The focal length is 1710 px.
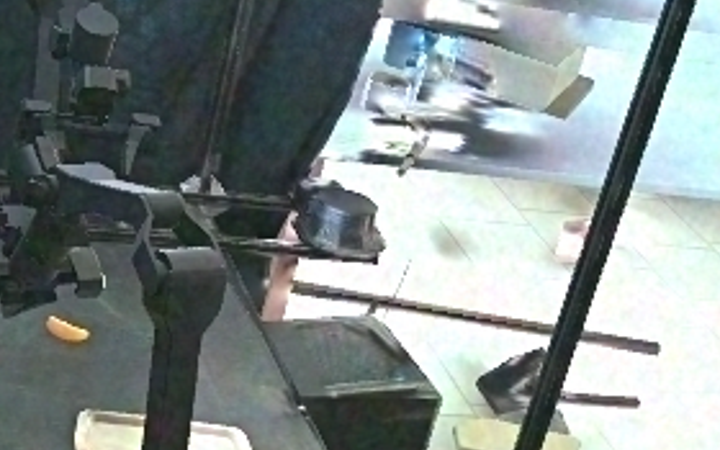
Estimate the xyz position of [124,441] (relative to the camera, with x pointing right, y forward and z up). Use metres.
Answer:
(-0.296, 2.144, -0.272)

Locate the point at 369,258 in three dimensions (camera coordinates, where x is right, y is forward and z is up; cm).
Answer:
(1.4, 277.3, -5.4)

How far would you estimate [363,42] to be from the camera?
2.95m

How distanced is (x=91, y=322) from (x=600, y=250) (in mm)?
978

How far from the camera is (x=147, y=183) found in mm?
2825

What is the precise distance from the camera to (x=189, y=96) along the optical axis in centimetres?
282.4

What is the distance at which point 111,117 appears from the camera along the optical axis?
284.6cm

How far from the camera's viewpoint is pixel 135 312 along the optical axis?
2456 millimetres

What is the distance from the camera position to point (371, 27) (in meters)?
2.95

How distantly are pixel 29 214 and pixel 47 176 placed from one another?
0.534 feet

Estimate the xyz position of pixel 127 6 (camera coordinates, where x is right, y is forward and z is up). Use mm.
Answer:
(-375, 2753, 352)

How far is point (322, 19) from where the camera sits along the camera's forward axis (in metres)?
2.92

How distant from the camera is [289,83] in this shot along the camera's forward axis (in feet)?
9.60

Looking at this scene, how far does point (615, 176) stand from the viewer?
1.60 meters
